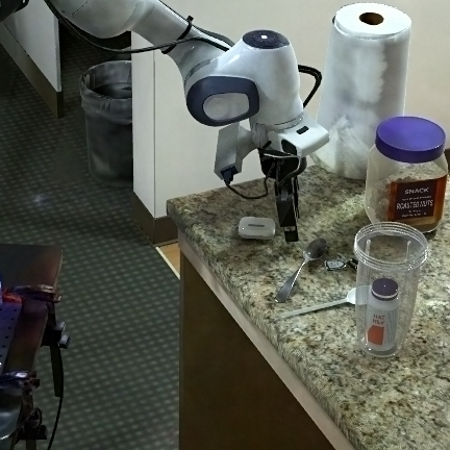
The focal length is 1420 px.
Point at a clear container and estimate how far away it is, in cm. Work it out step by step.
Pixel: (395, 245)
Edges: (390, 222), (390, 355)
Apparent span = 355 − 222 = 133 px
Actual span ≈ 19.9 cm
Depth = focal length × actual span ÷ apparent span = 1420 × 19.9 ÷ 133 = 212.5 cm
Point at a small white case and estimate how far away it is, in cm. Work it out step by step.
Pixel: (261, 227)
Edges: (238, 226), (274, 229)
Apparent span = √((274 − 238)² + (229 − 226)²) = 36 px
Actual span ≈ 6.0 cm
Depth = focal length × actual span ÷ apparent span = 1420 × 6.0 ÷ 36 = 236.7 cm
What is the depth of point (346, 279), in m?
2.267
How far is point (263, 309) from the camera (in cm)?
219.5
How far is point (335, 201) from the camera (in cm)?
245.5
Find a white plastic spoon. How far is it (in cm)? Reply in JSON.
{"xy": [351, 300], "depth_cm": 221.3}
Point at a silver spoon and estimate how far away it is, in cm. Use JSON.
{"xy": [315, 246], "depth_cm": 232.8}
